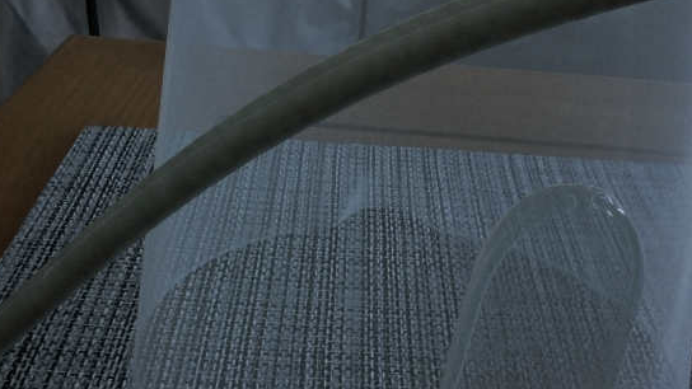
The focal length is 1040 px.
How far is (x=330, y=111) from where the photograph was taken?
7.8cm

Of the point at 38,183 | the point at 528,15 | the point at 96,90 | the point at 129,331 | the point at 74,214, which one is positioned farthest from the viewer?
the point at 96,90

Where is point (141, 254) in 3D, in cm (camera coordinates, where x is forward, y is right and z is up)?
(28.5, -5.6, -1.7)

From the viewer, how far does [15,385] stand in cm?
23.3

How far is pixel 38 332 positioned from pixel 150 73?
187 mm

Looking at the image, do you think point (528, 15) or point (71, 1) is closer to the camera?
point (528, 15)

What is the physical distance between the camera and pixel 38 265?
0.910 feet

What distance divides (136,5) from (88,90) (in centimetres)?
30.0

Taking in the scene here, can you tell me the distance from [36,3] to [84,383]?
1.619ft

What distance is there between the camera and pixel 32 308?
91mm

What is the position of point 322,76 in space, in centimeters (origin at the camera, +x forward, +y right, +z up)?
(7.8, -0.2, 0.9)

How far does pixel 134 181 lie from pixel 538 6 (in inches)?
10.35

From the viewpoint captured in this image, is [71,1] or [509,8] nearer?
[509,8]

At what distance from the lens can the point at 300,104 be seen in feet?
0.254

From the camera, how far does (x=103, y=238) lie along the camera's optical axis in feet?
0.284

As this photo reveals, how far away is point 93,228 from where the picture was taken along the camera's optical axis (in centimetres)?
9.1

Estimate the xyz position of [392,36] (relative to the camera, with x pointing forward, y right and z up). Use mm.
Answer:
(78, 3, 12)

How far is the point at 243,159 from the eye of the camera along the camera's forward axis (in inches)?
3.18

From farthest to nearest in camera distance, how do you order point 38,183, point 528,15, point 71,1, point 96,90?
point 71,1 → point 96,90 → point 38,183 → point 528,15

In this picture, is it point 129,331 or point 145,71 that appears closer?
point 129,331

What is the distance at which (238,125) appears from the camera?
0.264ft

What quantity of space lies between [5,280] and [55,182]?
5.6 cm

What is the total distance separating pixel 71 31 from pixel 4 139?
1.156ft
